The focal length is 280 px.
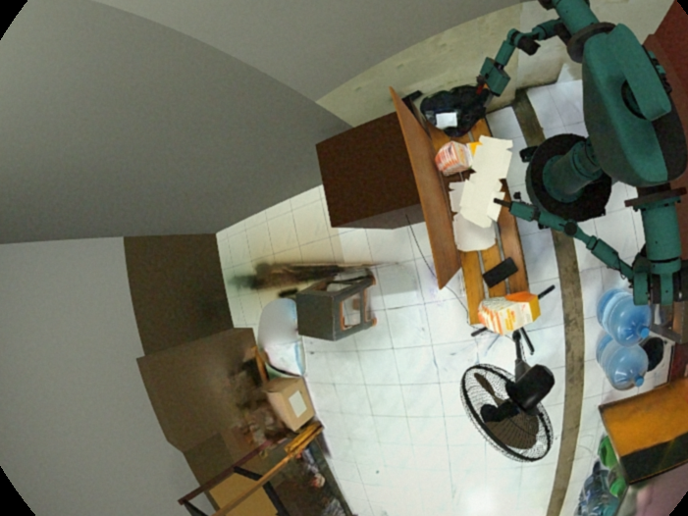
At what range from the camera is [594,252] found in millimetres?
660

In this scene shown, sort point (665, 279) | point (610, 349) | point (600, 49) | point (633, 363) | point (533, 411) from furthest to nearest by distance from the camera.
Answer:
point (610, 349), point (633, 363), point (533, 411), point (665, 279), point (600, 49)

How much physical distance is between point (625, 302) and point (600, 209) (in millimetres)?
509

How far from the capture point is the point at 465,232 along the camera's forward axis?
1227 mm

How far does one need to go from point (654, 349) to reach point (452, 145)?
1.946 m

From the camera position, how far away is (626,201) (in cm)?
37.4

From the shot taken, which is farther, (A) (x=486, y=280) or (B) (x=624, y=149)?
(A) (x=486, y=280)

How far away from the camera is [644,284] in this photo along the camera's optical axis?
358mm

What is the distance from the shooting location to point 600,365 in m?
1.143

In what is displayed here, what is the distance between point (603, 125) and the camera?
375 millimetres

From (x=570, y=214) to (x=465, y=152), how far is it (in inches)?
25.88

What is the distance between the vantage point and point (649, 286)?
35.1cm

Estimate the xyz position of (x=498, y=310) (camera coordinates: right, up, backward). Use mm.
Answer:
(622, -215, -1018)

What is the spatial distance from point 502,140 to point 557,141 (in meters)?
0.658

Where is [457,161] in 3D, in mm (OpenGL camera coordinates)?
(467, 398, -1056)

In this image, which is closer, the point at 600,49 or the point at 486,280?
the point at 600,49

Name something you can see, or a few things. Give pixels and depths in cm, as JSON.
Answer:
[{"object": "grey stool", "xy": [310, 308], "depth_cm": 166.0}, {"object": "takeaway meal boxes", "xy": [509, 319], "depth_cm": 100.9}, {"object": "blue water jug", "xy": [622, 313], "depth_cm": 92.0}, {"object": "black bag", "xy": [456, 96], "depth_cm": 106.2}]

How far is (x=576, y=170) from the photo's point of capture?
0.778 metres
